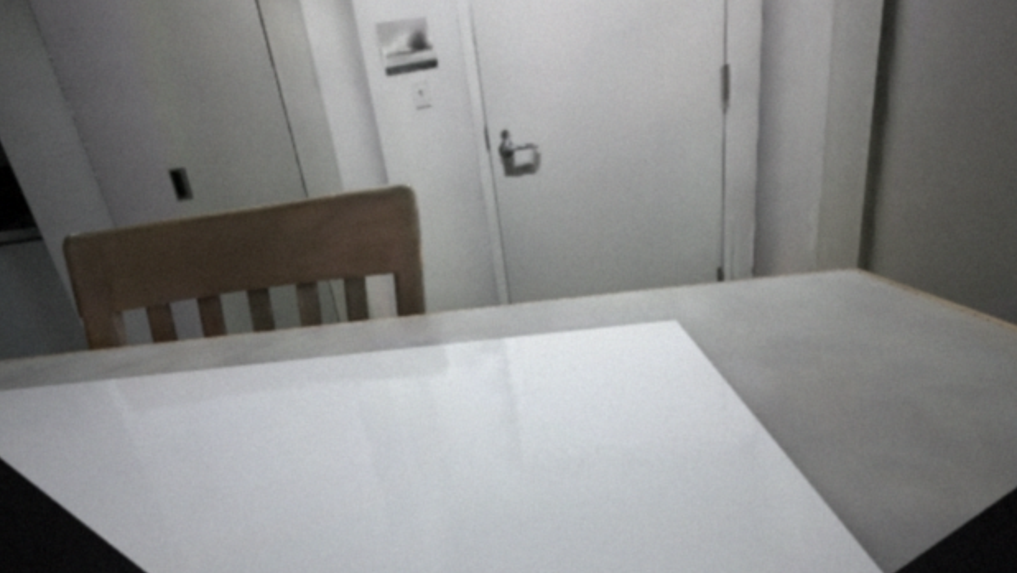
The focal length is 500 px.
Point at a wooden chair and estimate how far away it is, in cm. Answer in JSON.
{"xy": [339, 226], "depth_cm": 59.5}
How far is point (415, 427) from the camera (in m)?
0.276
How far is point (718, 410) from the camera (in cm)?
24.7
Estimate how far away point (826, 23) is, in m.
1.468
